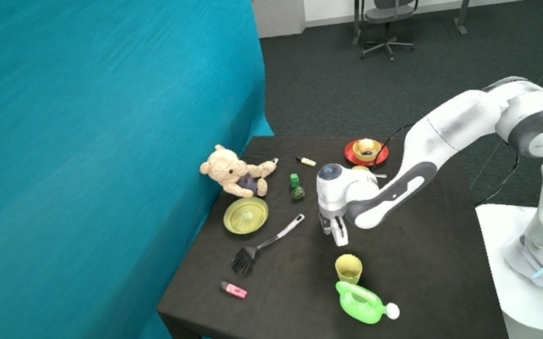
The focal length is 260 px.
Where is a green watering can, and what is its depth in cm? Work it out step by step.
Position in the image: (350, 301)
Edges: (357, 319), (371, 291)
Span in pixels = √((371 - 357)² + (319 - 291)²) = 31 px
True span ≈ 8.4 cm
Depth = focal length · true span / span in pixels = 260 · 8.4 / 31 = 70.5 cm
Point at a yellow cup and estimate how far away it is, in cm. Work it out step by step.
Position in the image: (350, 273)
Edges: (335, 264), (360, 272)
Span in pixels = √((360 - 335)² + (272 - 264)²) = 26 px
True span ≈ 8.1 cm
Depth = focal length · true span / span in pixels = 260 · 8.1 / 26 = 81.0 cm
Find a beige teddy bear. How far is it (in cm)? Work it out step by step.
Position in the image: (227, 172)
Edges: (201, 165), (263, 179)
Span in pixels = √((263 - 201)² + (179 - 165)²) = 64 px
True span ≈ 26.4 cm
Depth = focal length · true span / span in pixels = 260 · 26.4 / 64 = 107.2 cm
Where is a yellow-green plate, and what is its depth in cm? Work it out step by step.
Position in the image: (239, 211)
Edges: (224, 226), (267, 205)
Span in pixels = √((267 - 224)² + (226 - 205)²) = 48 px
True span ≈ 19.0 cm
Depth = focal length · true span / span in pixels = 260 · 19.0 / 48 = 102.9 cm
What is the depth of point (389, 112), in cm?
239.3
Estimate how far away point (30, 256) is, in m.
0.502
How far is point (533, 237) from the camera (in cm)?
78.8
